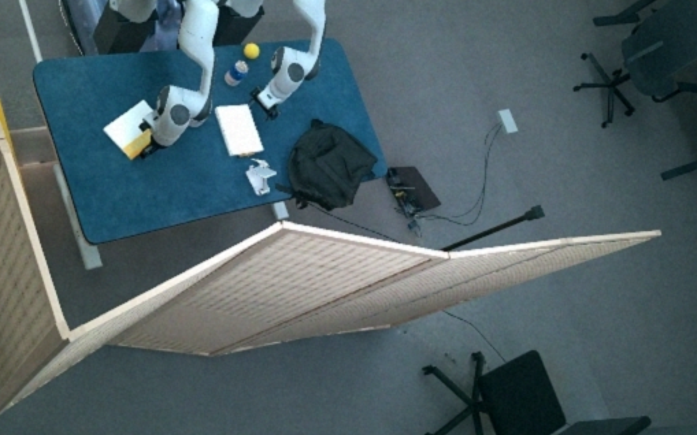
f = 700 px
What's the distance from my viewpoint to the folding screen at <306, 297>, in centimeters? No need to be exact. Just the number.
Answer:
232
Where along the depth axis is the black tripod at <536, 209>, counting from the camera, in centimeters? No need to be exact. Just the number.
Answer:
271
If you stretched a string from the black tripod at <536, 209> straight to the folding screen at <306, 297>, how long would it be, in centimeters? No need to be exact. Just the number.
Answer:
99
